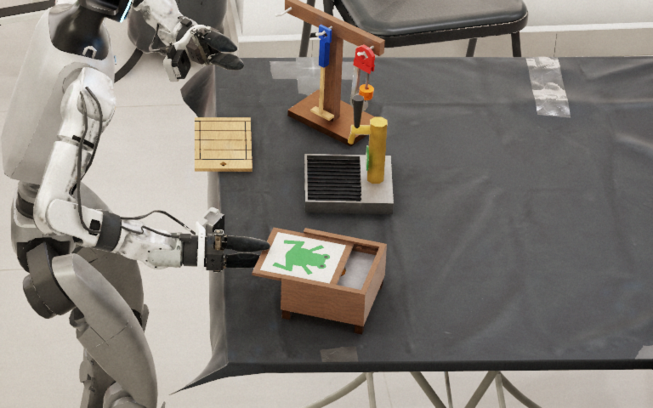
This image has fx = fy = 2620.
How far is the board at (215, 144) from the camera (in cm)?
473.4
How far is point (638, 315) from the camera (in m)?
4.45
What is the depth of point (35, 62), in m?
4.46
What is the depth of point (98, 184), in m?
5.97
